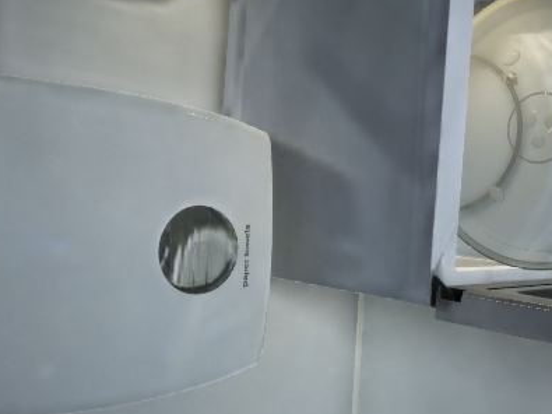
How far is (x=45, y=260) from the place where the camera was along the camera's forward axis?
0.53m

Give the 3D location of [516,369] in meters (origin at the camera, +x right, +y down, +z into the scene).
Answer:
(0.262, 0.177, 0.807)

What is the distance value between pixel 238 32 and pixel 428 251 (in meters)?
0.32

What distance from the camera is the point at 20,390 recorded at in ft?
1.72

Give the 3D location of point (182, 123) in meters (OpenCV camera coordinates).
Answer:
(-0.075, -0.067, 0.611)

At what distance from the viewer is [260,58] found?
748 millimetres

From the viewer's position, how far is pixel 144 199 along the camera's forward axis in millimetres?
579

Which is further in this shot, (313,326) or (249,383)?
(313,326)

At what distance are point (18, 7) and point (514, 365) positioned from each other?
60.9 centimetres

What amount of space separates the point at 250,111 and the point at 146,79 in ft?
0.35

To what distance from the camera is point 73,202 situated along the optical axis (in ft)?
1.77

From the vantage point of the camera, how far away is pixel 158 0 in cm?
73.7

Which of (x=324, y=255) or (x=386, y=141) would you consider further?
(x=324, y=255)

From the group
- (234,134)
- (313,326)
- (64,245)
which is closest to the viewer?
(64,245)

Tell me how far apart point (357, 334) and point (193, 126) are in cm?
45.1

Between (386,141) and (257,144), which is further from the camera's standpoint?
(257,144)

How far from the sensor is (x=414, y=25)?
613mm

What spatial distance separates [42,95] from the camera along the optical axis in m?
0.53

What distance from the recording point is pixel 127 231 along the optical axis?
1.865ft

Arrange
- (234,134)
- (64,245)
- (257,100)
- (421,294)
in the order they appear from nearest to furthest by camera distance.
(64,245) → (421,294) → (234,134) → (257,100)

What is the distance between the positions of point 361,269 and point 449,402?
311 mm

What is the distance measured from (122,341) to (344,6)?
0.35 m

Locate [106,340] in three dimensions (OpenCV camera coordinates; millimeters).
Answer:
(-124, 98, 562)
